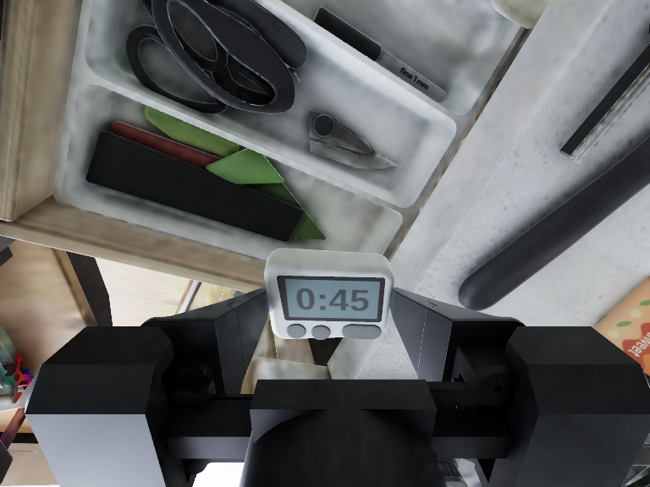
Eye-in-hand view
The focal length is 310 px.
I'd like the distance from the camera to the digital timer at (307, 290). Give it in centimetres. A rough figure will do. 17 cm.
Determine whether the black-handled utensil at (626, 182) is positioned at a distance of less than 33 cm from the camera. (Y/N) Y.
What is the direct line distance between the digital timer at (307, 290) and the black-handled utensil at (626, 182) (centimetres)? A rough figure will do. 19 cm.
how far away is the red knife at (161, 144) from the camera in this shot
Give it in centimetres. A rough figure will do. 26 cm.
